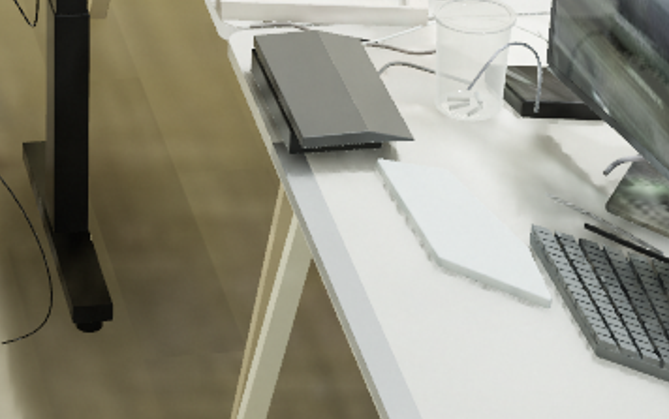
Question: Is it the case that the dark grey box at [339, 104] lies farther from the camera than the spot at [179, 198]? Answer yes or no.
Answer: no

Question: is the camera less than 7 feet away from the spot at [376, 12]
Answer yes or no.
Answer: no

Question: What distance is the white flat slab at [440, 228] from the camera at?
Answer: 11.9 feet

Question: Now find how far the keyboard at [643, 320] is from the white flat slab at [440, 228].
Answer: 1.0 feet

